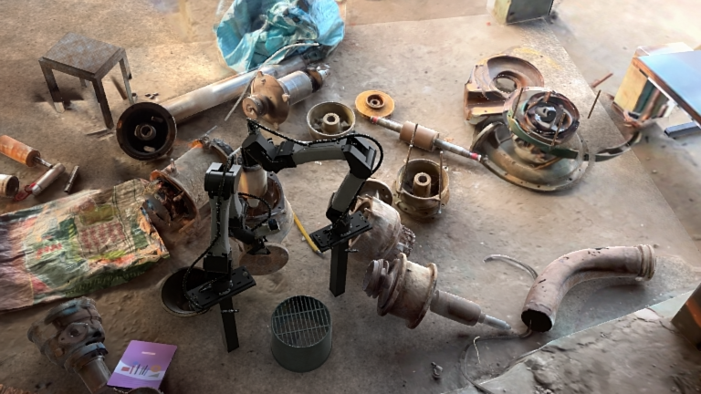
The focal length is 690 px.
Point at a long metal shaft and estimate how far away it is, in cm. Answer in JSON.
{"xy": [423, 139], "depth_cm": 318.0}
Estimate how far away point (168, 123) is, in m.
3.08
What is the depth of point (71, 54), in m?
3.08
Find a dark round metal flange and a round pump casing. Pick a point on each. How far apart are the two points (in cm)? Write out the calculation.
Dark round metal flange: at (131, 139), depth ≈ 309.3 cm
Round pump casing: at (552, 154), depth ≈ 314.7 cm
Offset across the image ≈ 189.2 cm
Depth offset = 314.7 − 309.3 = 5.4 cm
Straight-line distance = √(offset across the image² + depth offset²) = √(189.2² + 5.4²) = 189.3 cm
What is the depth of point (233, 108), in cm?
325.6
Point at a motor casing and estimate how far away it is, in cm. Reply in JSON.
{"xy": [178, 202], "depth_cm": 269.0}
